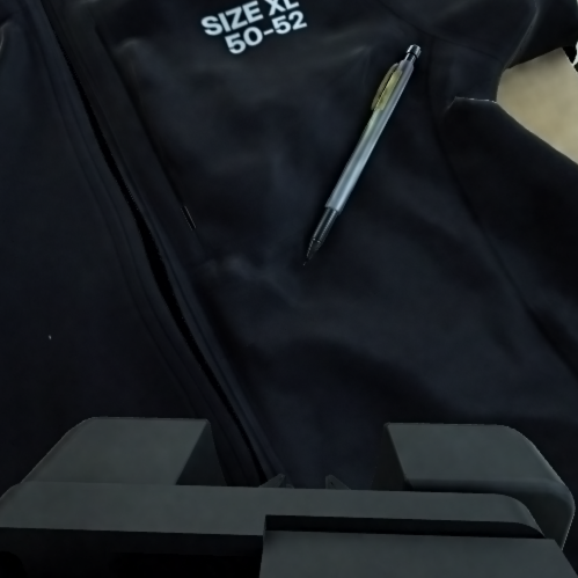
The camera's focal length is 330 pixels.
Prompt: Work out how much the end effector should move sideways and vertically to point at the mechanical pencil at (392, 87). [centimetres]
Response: 4.6 right, then 17.1 up

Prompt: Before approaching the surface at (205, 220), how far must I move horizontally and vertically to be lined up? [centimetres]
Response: 5.6 left, then 10.0 up

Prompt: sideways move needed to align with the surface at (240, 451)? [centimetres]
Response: 3.2 left

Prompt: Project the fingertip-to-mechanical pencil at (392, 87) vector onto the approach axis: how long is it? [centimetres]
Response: 10.7

